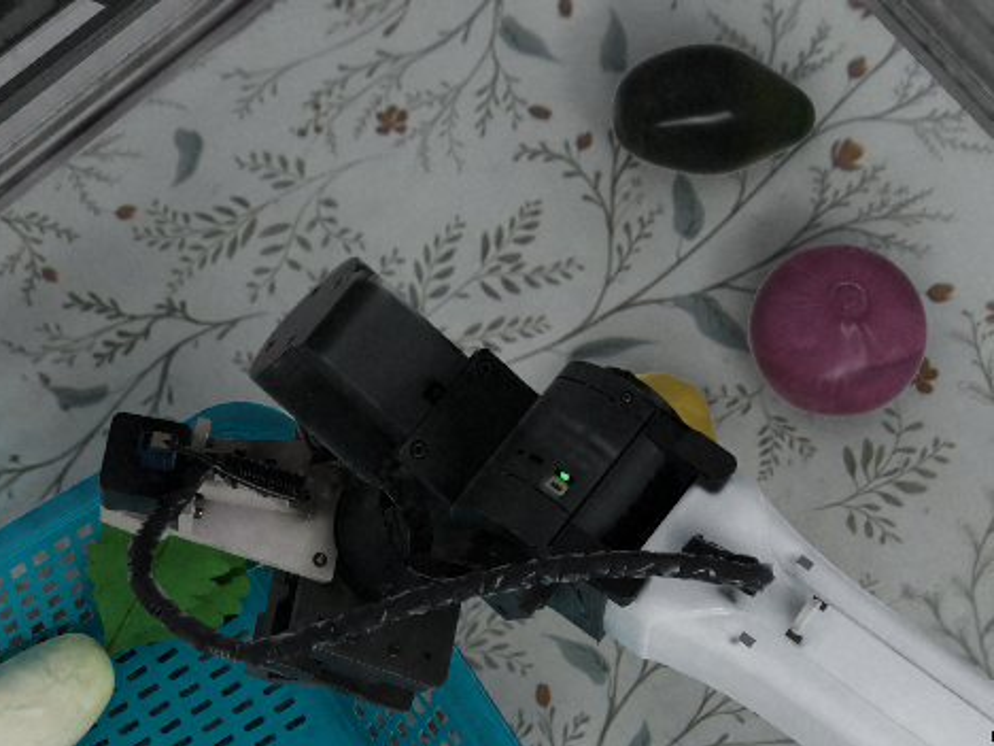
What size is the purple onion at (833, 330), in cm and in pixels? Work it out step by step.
Real size: about 7.7 cm
Edges: (747, 330), (928, 330)
Apparent size = 928 - 747 = 181 px
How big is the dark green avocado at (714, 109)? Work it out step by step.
Real size: about 9.0 cm
Edges: (611, 109), (815, 109)
Apparent size = 815 - 611 = 204 px
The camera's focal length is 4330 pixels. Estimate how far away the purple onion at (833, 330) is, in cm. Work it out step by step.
Depth = focal length * real size / apparent size = 4330 * 7.7 / 181 = 184.2 cm
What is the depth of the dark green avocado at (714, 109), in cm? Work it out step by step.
Depth = focal length * real size / apparent size = 4330 * 9.0 / 204 = 191.0 cm
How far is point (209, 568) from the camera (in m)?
1.791
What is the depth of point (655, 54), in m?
1.886
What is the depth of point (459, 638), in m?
1.849
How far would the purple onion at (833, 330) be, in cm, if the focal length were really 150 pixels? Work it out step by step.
Depth = focal length * real size / apparent size = 150 * 7.7 / 181 = 6.4 cm
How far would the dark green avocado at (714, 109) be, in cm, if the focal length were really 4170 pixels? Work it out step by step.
Depth = focal length * real size / apparent size = 4170 * 9.0 / 204 = 184.0 cm
